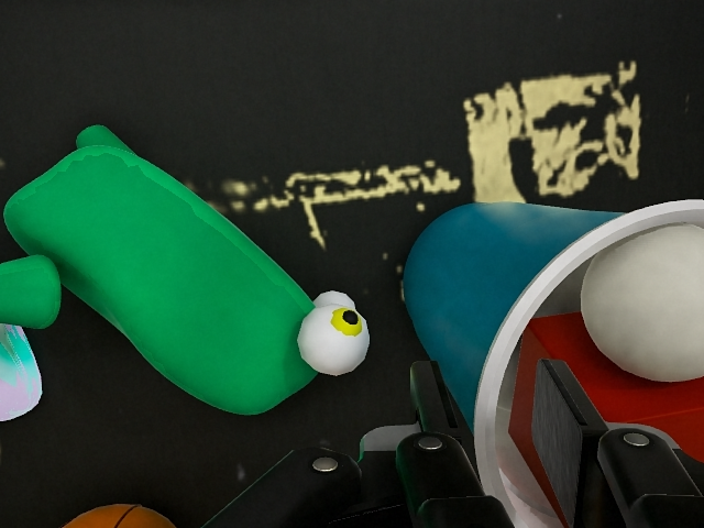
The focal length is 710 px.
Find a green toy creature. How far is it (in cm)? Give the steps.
Location: (158, 289)
Endpoints: (12, 196), (294, 392)
Size in pixels = √((294 − 12)² + (392 − 196)²) = 343 px
Actual size ≈ 10.7 cm
Depth = focal length × actual size / size in pixels = 710 × 10.7 / 343 = 22.1 cm
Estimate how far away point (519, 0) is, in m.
0.266
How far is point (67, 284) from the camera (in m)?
0.224
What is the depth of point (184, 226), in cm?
21.0
